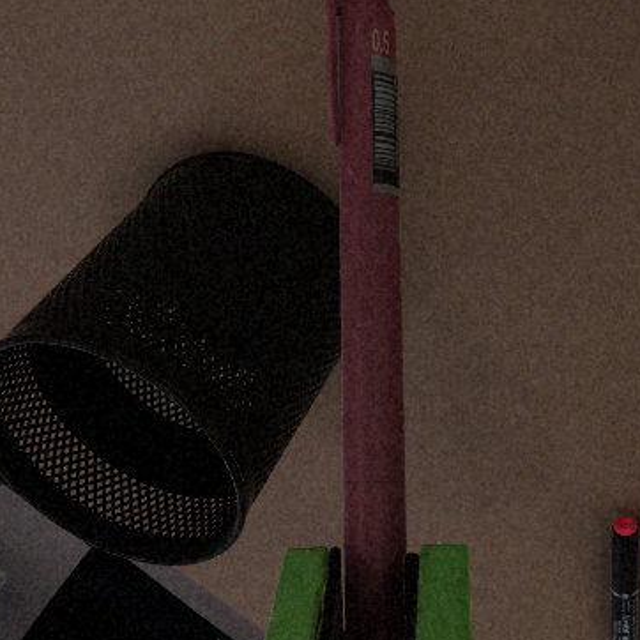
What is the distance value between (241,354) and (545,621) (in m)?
0.21

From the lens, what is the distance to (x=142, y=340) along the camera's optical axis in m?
0.25

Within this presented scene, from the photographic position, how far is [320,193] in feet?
1.02

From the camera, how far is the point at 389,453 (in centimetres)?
15.5

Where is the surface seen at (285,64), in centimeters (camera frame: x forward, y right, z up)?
(29.3, -0.9, 7.2)

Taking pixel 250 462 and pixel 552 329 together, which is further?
pixel 552 329

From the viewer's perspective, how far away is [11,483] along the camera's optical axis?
29.4 cm

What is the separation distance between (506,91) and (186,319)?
105mm

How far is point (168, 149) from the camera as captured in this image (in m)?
0.33

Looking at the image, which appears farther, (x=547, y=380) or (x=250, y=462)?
(x=547, y=380)

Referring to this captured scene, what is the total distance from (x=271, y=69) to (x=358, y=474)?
0.562ft

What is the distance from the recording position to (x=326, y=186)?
0.31 meters

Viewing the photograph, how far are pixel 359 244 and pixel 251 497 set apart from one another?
126mm

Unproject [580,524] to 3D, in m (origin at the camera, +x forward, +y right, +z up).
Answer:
(0.356, 0.095, -0.075)

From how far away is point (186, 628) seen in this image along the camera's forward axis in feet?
5.04

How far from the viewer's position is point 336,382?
1.185ft
